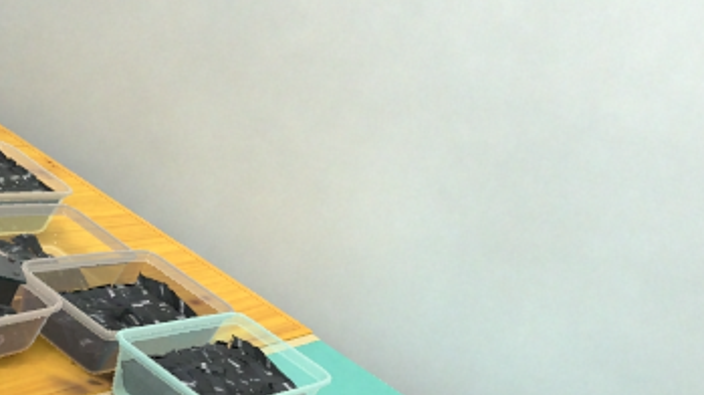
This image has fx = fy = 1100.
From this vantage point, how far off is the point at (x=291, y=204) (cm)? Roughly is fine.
122 cm
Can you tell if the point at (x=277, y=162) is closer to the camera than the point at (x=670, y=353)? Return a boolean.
false
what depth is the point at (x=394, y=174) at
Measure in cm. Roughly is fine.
115 cm
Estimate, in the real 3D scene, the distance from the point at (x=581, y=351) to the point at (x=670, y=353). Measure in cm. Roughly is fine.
9 cm
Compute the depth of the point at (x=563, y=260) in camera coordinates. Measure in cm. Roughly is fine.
107 cm
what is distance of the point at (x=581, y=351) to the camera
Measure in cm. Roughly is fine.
106 cm
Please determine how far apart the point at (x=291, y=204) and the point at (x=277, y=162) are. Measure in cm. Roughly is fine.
5 cm
